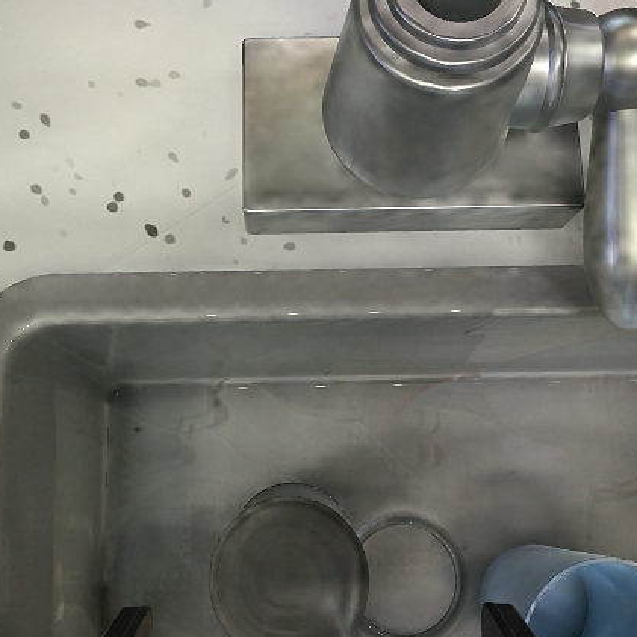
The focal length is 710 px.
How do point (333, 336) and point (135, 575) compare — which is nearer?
point (333, 336)

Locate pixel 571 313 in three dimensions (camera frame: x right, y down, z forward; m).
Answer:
(0.069, -0.001, 0.196)

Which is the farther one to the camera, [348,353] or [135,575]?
[135,575]

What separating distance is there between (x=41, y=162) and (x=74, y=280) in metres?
0.038

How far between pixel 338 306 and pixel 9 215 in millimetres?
97

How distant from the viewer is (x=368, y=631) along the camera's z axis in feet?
0.805

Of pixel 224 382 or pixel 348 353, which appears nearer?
pixel 348 353

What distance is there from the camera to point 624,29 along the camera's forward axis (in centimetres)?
15.5

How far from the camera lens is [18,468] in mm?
196

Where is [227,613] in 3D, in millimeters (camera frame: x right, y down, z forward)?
(-24, 78, 189)

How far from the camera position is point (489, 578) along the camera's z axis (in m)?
0.240

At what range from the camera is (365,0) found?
0.457 ft

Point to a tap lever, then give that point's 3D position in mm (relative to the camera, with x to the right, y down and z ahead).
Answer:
(625, 156), at (70, -37, 163)

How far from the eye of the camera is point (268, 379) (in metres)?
0.256

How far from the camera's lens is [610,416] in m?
0.260

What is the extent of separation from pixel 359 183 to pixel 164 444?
12.5 cm

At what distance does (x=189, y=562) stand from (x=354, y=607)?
0.080 meters

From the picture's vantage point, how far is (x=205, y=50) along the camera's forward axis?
0.687ft
